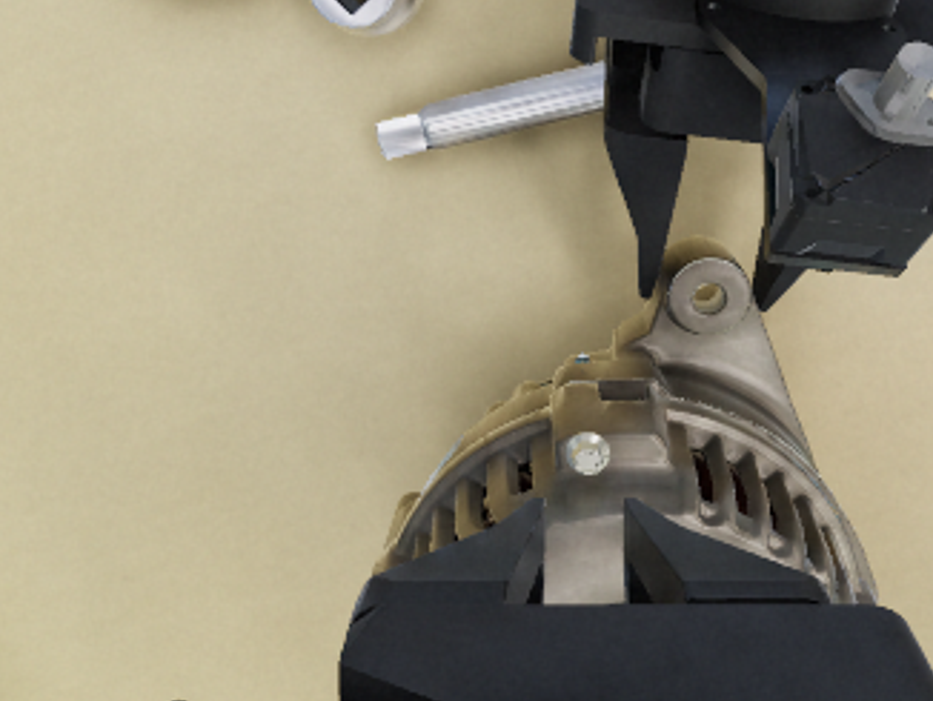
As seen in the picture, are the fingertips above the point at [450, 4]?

no

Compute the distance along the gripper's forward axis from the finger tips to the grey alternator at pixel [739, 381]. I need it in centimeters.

8.8

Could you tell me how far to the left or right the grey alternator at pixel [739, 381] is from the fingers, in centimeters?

right by 4.8

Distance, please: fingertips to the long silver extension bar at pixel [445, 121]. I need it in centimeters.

15.4

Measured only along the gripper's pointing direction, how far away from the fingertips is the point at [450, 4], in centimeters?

14.7

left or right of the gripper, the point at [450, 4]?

left

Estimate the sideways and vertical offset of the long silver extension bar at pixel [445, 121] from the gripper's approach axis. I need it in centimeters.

left by 4.3, up by 6.8

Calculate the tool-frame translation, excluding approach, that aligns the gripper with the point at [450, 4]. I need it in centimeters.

left by 4.2, up by 10.5

